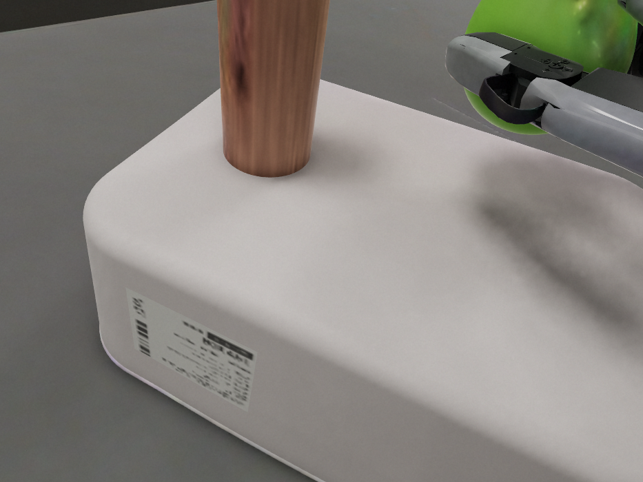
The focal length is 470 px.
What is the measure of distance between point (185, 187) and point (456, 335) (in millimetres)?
133

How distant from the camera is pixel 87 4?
1.107 meters

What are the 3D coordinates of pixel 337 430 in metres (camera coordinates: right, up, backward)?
(0.006, -0.077, -0.190)

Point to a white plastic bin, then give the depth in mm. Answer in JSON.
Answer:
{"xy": [496, 365], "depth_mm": 168}

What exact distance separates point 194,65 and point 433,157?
12.79 inches

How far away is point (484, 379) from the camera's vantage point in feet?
0.535

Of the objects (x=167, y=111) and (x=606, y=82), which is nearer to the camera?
(x=606, y=82)

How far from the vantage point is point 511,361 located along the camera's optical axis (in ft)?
0.556

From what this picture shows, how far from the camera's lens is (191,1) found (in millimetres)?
1242

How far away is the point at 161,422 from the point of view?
0.229 meters

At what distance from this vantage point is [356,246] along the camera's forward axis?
20.0cm

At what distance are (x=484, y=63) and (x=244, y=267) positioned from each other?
11.4 centimetres

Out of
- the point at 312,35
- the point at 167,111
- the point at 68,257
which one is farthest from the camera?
the point at 167,111

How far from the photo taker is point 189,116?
252mm

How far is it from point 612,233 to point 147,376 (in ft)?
0.789

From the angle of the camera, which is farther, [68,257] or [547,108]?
[68,257]

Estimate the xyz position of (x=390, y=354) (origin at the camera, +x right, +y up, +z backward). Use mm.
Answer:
(24, -40, -165)

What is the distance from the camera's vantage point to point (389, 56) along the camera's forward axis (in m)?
0.541
